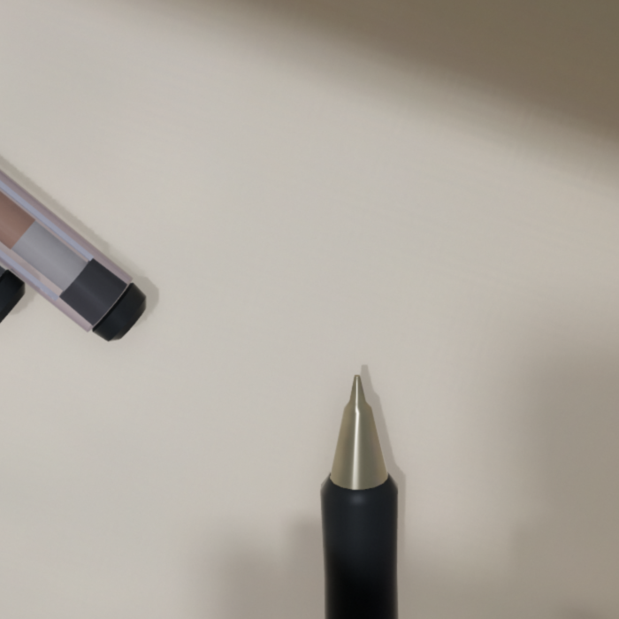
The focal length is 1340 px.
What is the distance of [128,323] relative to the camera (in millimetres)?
186

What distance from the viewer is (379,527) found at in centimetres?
19.3

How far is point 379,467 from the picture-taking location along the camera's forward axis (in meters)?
0.193

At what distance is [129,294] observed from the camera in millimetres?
186

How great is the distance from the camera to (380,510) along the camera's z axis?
192 millimetres

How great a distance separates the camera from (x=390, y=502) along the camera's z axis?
0.634 feet

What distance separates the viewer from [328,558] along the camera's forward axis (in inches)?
7.77

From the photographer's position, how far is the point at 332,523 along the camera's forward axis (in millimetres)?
194
